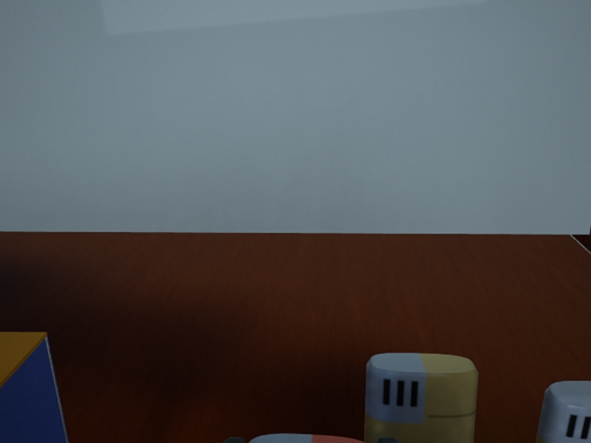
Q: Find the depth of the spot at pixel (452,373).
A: 0.125 m
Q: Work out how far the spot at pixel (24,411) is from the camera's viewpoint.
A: 0.129 m
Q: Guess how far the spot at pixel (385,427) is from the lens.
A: 0.128 m
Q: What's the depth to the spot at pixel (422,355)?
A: 0.134 m
